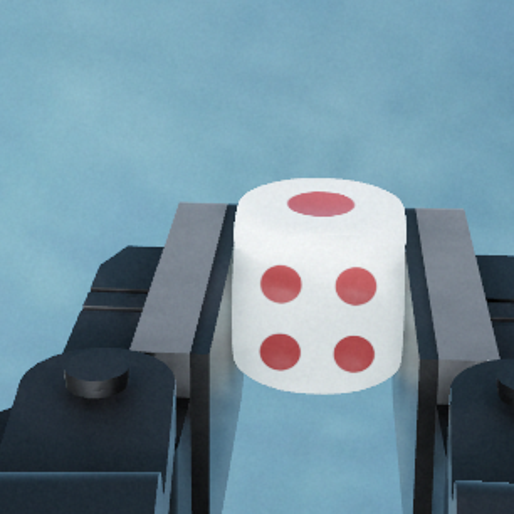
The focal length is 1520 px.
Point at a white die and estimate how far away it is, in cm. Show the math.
Position in the image: (350, 316)
Opposite edges: (316, 392), (321, 178)
Span in the image = √((321 − 316)² + (392 − 178)²) = 214 px
Physical span ≈ 2.2 cm
Distance from the camera = focal length × physical span ÷ span in the image = 1520 × 2.2 ÷ 214 = 15.6 cm
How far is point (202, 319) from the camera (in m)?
0.130
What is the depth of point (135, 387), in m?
0.117
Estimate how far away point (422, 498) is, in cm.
12.8
